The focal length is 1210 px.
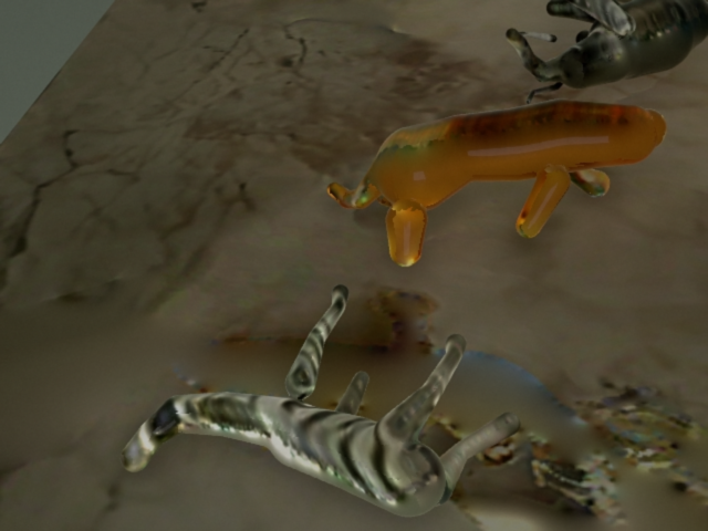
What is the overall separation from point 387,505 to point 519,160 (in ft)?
0.583

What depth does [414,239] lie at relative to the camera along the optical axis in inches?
19.52

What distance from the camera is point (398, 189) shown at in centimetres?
49.7

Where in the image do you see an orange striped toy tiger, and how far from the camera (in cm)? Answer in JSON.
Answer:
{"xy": [429, 165], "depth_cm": 49.3}

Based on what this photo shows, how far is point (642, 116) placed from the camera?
0.500 m

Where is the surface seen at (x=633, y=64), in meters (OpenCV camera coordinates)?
(0.138, -0.099, 0.597)

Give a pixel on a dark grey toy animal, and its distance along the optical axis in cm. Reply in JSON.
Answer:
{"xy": [626, 52], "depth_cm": 59.2}

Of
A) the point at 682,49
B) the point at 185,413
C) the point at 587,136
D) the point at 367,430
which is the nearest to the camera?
the point at 367,430

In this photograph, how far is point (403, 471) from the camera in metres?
0.375

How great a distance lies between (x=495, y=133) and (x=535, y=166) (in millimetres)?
22

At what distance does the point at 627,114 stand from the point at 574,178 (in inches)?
1.64

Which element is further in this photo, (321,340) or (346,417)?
(321,340)

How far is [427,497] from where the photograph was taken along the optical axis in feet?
1.233

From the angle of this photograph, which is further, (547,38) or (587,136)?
(547,38)

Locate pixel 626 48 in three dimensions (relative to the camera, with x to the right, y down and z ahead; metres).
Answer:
(0.133, -0.106, 0.592)

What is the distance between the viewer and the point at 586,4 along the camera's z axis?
1.980 feet

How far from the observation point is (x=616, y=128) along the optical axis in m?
0.497

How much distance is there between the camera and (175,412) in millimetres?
418

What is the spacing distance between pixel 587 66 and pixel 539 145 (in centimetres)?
11.2
